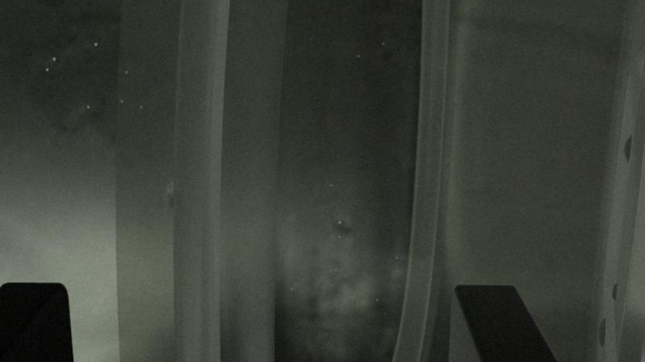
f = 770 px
depth of point <64, 231>
Report lengths in metres. Answer in a sentence.
Answer:
From the lens, point <64, 231> is about 0.18 meters away.
How far would I have to move to get from point <40, 289> to point <64, 231> in a straight line, in metres? Answer in a sentence.
Answer:
From point <40, 289> to point <64, 231> it is 0.10 meters.
Which of point <40, 289> and point <25, 91> is the camera farther from? Answer in a sentence.
Answer:
Of point <40, 289> and point <25, 91>, the more remote from the camera is point <25, 91>.
How far off is point <52, 201> from whoever took this picture, in metres? Answer in a sentence.
Answer:
Point <52, 201> is at a depth of 0.18 meters.
